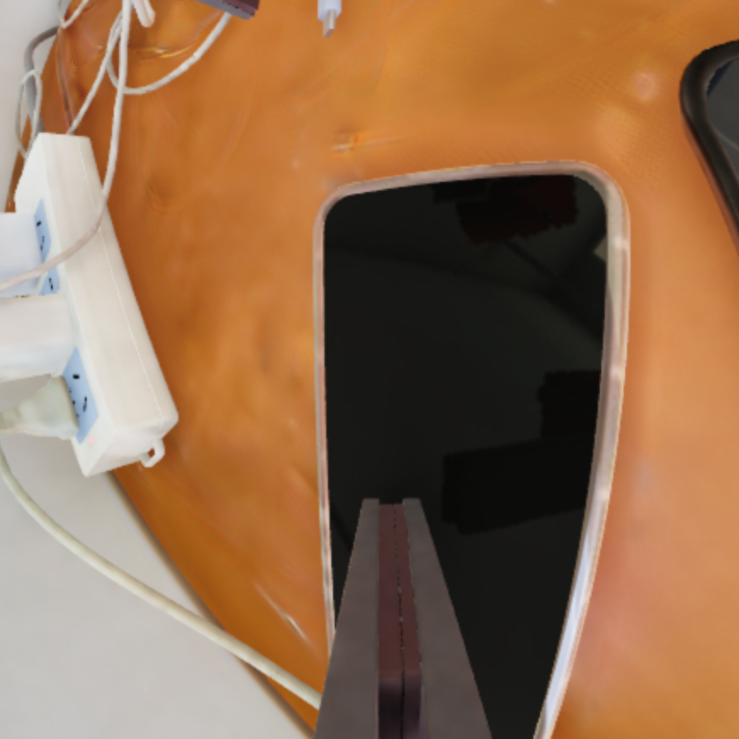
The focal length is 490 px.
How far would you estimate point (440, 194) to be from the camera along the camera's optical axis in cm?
10.6

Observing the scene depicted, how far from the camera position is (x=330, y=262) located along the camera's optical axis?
0.411 ft

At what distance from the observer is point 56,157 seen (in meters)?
0.203

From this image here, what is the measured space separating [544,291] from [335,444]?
0.223 feet

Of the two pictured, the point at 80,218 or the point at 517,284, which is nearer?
the point at 517,284

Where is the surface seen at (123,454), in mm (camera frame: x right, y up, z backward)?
(-108, -33, -192)

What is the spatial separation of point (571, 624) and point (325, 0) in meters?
0.187

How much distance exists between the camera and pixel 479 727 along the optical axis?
0.037m

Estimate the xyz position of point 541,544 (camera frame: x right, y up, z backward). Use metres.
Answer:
(0.039, -0.038, -0.100)

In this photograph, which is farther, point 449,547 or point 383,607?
point 449,547

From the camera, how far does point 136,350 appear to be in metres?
0.192

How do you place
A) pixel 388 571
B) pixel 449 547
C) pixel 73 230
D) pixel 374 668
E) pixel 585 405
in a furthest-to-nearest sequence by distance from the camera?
pixel 73 230, pixel 449 547, pixel 585 405, pixel 388 571, pixel 374 668

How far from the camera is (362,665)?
4.8 cm

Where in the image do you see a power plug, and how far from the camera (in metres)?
(41, 408), 0.173 metres

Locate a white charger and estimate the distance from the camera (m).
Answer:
(36,320), 0.167 m

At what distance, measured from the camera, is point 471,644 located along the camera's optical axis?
112mm

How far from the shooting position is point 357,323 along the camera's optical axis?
122 millimetres

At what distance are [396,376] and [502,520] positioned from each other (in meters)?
0.042
